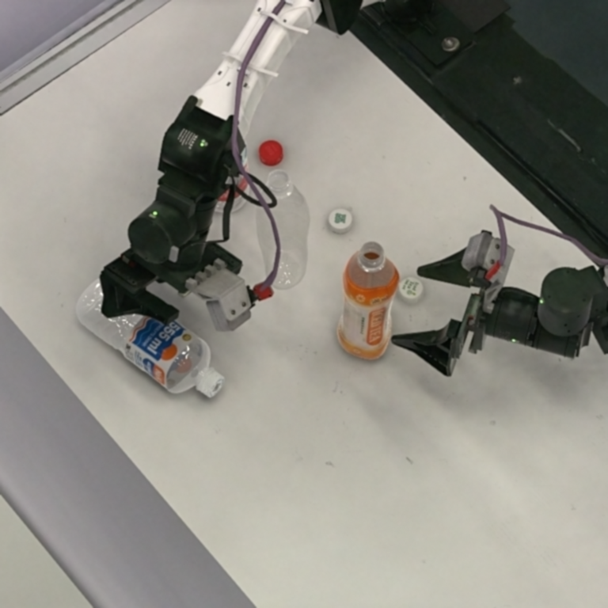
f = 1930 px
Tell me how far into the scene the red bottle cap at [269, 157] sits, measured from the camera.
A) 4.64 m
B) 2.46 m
B
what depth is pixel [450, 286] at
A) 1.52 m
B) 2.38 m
B
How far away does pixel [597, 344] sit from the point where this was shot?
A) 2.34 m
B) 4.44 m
A
